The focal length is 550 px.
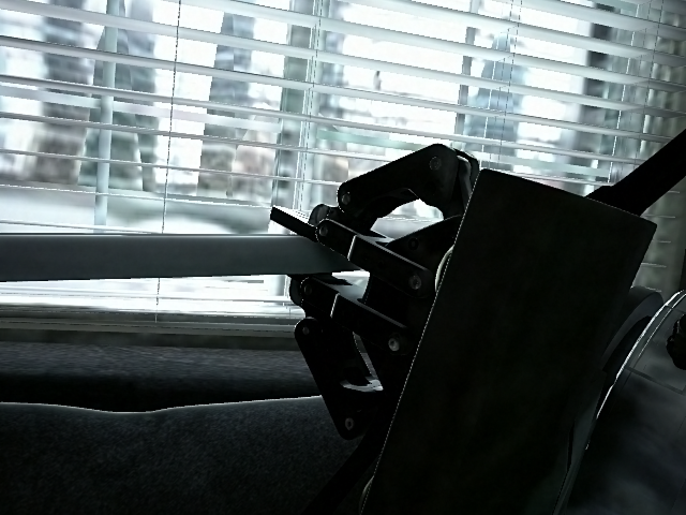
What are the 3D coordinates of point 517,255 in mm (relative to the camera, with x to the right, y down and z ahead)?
(32, 0, 100)

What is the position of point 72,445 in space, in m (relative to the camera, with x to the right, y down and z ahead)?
(-0.217, 0.151, 0.442)

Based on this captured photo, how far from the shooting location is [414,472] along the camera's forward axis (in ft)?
0.381

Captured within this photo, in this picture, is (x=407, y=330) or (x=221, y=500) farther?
(x=221, y=500)

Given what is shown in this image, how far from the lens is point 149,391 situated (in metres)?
0.588

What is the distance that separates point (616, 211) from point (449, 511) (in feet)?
0.218

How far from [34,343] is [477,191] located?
664 mm

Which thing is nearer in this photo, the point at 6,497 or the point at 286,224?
the point at 286,224

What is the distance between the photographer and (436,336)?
0.381 ft

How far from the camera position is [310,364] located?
0.831 feet

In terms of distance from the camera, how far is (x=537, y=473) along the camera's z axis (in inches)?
4.65

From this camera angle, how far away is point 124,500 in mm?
426

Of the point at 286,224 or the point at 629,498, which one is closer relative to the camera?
the point at 629,498

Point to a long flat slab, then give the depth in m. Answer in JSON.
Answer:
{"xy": [139, 247], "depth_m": 0.225}

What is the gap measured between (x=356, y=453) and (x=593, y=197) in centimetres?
13.2

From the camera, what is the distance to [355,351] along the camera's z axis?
26.5 cm

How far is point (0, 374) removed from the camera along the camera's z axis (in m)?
0.548

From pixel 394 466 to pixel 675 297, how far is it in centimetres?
9.6
